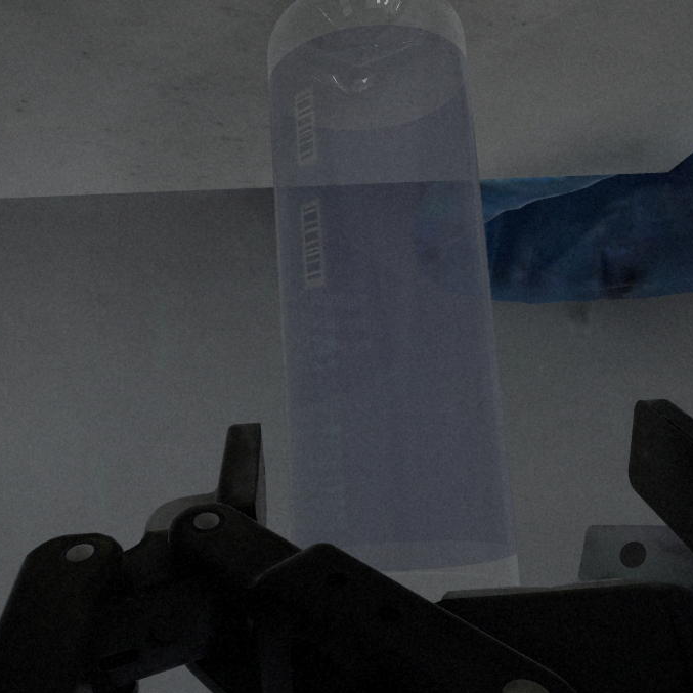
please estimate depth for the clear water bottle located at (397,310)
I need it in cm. 21.1 cm
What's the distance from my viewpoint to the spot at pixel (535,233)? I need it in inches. 35.8 in
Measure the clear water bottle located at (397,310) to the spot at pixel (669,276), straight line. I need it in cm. 81.5 cm
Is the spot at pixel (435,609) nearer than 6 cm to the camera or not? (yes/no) No
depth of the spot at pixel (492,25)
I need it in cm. 27.2 cm
